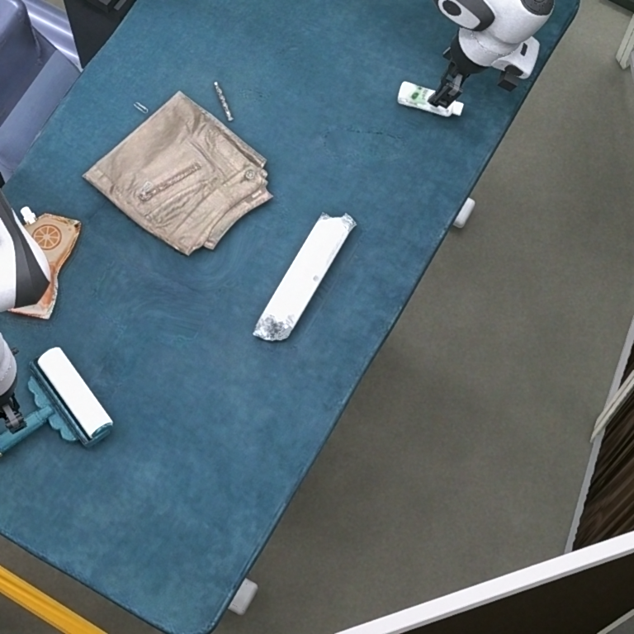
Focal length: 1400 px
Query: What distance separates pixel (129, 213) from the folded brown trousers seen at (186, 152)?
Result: 0.5 feet
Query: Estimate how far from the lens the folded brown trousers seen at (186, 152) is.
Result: 7.9 feet
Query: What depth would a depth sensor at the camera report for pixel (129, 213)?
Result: 7.7 feet
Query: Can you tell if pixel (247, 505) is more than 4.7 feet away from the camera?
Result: yes
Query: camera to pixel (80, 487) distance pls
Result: 7.3 feet
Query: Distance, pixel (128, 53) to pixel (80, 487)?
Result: 2.6 feet
